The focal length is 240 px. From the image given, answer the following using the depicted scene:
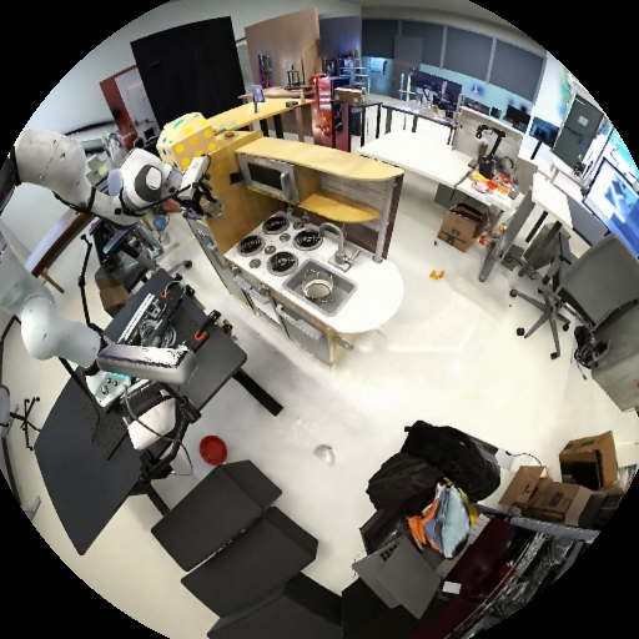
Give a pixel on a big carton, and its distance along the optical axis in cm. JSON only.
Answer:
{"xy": [462, 236], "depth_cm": 160.7}

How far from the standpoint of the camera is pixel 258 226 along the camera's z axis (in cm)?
112.0

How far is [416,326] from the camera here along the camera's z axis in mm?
1436

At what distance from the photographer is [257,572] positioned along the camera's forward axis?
25.32 inches

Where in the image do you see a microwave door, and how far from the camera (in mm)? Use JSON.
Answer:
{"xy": [262, 179], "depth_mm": 814}

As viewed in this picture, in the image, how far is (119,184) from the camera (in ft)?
3.14

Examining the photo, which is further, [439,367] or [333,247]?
[439,367]

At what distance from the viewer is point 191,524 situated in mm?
647

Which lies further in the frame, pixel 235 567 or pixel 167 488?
pixel 167 488

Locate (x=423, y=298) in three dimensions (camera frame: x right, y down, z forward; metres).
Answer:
(0.699, -0.138, 1.526)

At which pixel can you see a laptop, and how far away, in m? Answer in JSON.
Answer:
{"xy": [406, 574], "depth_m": 0.436}

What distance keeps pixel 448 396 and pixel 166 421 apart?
53.29 inches

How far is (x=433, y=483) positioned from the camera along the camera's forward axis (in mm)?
692

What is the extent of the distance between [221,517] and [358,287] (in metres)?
1.07

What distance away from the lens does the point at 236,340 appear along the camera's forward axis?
2.805 ft

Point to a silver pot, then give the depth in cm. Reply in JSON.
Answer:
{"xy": [310, 286], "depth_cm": 100.3}

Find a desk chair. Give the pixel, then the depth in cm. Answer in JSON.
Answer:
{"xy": [574, 277], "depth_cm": 83.7}

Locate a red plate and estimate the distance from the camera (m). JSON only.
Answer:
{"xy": [217, 449], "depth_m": 1.127}

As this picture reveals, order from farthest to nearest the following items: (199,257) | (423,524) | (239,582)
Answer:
(199,257)
(239,582)
(423,524)

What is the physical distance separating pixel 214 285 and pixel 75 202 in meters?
1.41

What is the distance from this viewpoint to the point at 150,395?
1.953ft

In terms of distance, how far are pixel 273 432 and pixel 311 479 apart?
326mm

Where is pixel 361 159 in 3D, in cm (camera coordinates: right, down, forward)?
(13.0, -49.8, 63.3)
